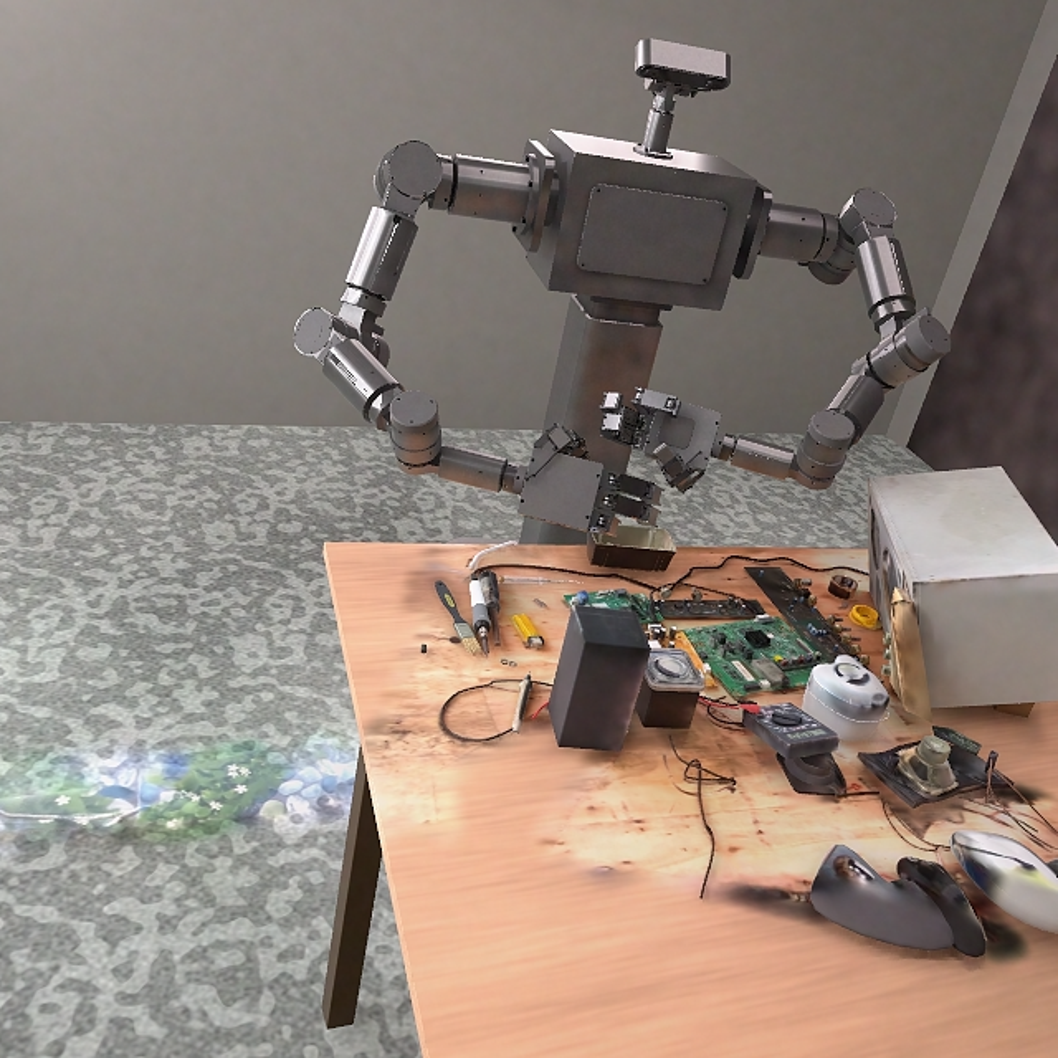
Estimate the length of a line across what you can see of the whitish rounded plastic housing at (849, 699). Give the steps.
Physical size ≈ 10.7 cm
Opposite edges: (811, 672), (880, 722)
Apparent size = √((880 - 811)² + (722 - 672)²) = 85 px
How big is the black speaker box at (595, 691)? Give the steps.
Physical size ≈ 17.4 cm
Opposite edges: (581, 748), (616, 610)
Apparent size = √((616 - 581)² + (748 - 610)²) = 142 px
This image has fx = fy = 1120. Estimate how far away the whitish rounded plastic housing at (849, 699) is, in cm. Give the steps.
Distance from the camera = focal length × physical size / apparent size = 1120 × 10.7 / 85 = 141.0 cm
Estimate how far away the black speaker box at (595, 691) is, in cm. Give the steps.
Distance from the camera = focal length × physical size / apparent size = 1120 × 17.4 / 142 = 137.2 cm
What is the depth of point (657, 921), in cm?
113.8
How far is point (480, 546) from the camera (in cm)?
174.2
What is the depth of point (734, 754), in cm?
140.2
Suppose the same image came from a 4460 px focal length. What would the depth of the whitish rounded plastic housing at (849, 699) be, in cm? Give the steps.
Distance from the camera = focal length × physical size / apparent size = 4460 × 10.7 / 85 = 561.4 cm
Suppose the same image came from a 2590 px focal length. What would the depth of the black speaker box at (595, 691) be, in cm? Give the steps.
Distance from the camera = focal length × physical size / apparent size = 2590 × 17.4 / 142 = 317.4 cm
